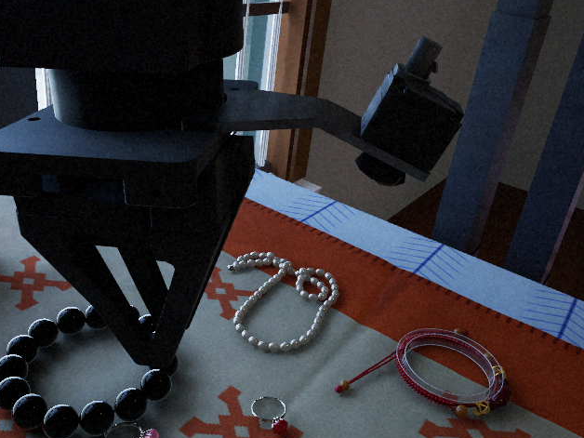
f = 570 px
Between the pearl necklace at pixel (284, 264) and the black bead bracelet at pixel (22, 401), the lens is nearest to the black bead bracelet.
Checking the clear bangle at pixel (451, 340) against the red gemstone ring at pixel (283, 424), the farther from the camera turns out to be the clear bangle.
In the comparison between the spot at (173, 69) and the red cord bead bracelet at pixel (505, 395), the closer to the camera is the spot at (173, 69).
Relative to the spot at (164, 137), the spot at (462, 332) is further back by 19.9 cm.
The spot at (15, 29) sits 15.1 cm from the camera.
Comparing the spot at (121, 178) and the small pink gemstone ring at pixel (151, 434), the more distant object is the small pink gemstone ring at pixel (151, 434).
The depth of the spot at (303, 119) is 17.6 cm.
